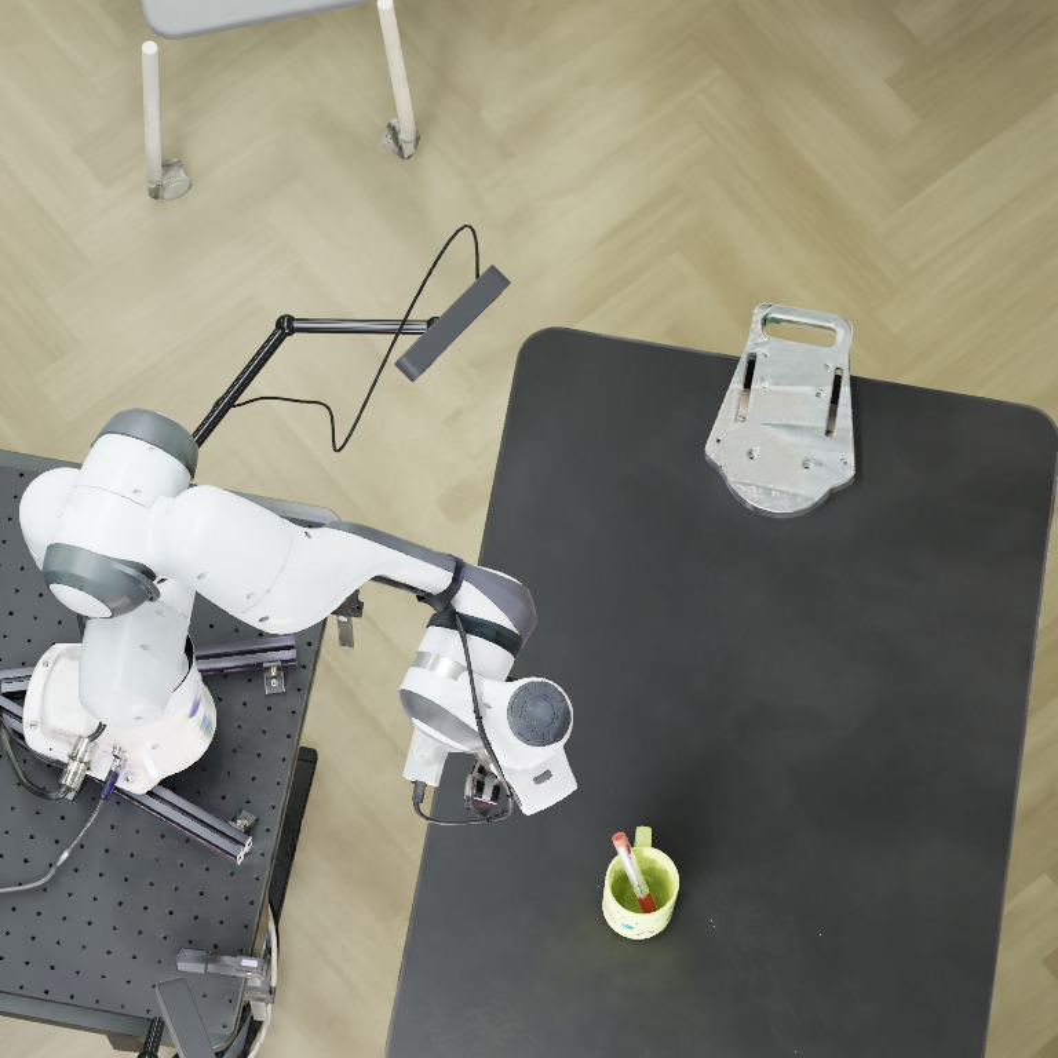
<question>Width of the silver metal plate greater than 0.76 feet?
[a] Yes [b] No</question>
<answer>[b]</answer>
